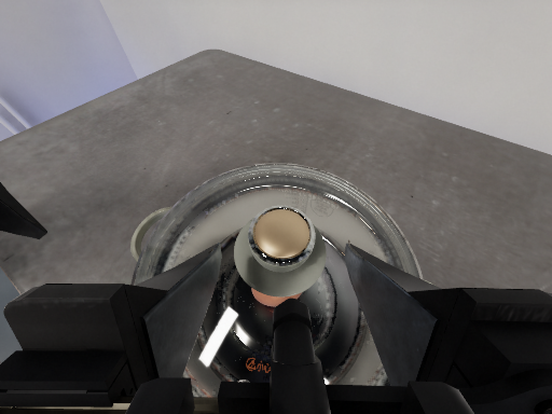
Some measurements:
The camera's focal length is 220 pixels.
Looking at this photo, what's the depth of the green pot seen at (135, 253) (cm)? I'd estimate 21.1 cm.
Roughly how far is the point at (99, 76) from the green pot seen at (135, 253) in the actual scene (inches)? They're about 54.0 in apart.
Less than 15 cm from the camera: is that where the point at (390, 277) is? Yes
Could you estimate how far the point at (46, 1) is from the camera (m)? Close to 0.873 m.
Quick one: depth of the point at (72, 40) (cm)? Roughly 98.1 cm.
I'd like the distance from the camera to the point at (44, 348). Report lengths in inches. Somewhere near 2.3 in.
